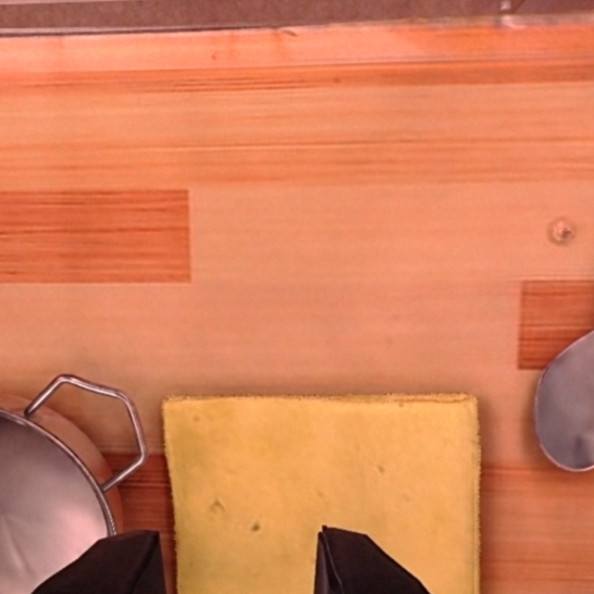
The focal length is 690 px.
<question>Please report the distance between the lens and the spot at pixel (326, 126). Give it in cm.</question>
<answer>around 22.9 centimetres</answer>
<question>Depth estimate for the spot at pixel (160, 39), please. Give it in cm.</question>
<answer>around 22.7 centimetres</answer>
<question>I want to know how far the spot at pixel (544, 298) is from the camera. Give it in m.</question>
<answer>around 0.232 metres</answer>
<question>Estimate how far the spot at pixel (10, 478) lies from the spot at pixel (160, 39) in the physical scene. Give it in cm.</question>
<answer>around 15.9 centimetres</answer>
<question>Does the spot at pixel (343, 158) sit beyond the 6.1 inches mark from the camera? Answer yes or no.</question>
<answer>yes</answer>
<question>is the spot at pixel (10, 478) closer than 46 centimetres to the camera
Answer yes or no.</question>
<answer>yes</answer>
